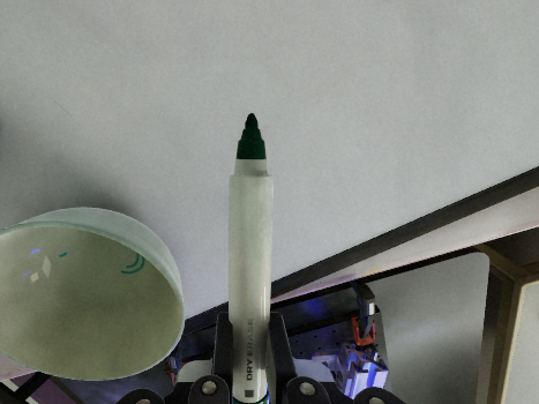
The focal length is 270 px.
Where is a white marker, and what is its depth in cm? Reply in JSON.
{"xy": [255, 206], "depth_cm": 9.9}
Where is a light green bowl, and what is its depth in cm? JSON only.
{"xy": [67, 284], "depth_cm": 25.5}
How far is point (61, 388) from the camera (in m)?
1.569
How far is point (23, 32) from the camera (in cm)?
17.9
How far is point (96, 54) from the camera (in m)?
0.187
